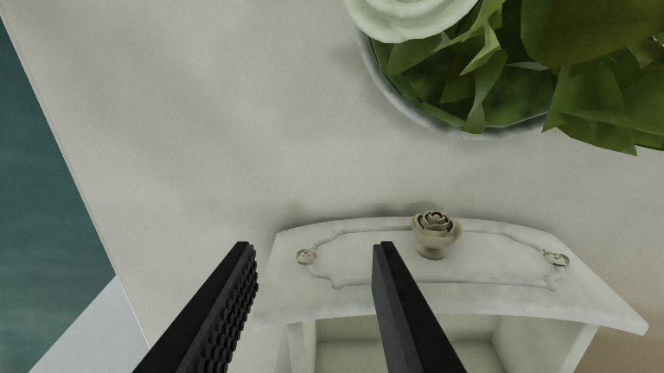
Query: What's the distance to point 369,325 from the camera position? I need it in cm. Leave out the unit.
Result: 23.0
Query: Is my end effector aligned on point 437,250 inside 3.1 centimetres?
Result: no
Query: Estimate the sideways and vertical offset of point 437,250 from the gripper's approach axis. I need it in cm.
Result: right by 6.0, down by 1.2
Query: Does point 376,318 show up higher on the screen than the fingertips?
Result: no
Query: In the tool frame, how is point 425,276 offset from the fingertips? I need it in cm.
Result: right by 5.0, down by 1.7, forward by 1.7
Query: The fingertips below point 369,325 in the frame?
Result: no
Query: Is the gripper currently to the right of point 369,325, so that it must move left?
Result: no
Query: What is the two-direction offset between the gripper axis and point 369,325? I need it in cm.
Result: right by 3.5, down by 10.3
